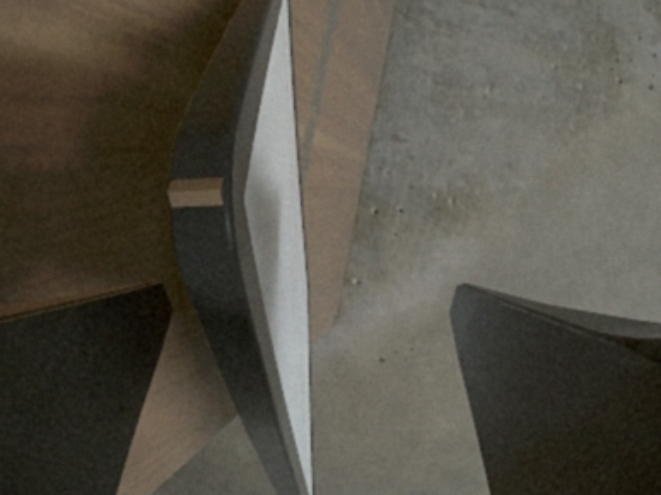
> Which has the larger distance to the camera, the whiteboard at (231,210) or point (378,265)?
Point (378,265).
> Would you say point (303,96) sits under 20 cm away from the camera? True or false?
False.
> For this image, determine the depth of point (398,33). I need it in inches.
About 21.4 in.
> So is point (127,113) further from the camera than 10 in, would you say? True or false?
False.
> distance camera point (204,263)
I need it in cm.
About 7.2 cm.
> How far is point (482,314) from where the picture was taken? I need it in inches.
About 3.5 in.
